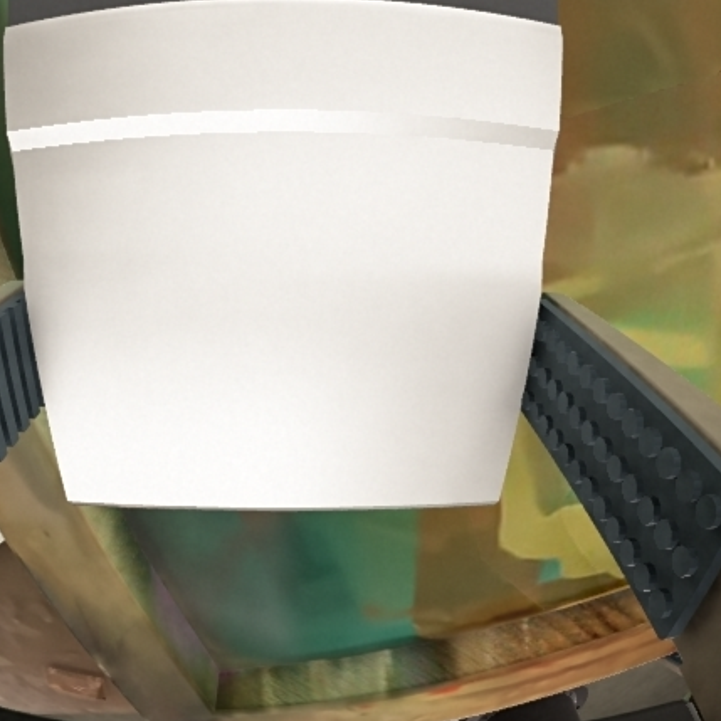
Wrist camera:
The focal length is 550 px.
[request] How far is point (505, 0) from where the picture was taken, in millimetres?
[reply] Roughly 66 millimetres
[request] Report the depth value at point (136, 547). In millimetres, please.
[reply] Roughly 173 millimetres
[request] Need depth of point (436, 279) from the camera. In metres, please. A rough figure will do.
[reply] Roughly 0.08 metres
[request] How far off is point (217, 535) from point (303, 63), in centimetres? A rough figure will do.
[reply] Roughly 15 centimetres
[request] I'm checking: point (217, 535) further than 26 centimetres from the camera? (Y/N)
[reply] N
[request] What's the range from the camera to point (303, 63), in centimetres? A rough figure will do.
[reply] Roughly 7 centimetres
